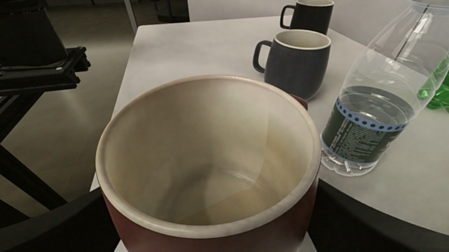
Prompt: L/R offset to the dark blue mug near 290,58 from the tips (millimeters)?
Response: right by 93

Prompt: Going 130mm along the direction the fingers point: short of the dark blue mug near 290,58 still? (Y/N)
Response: Y

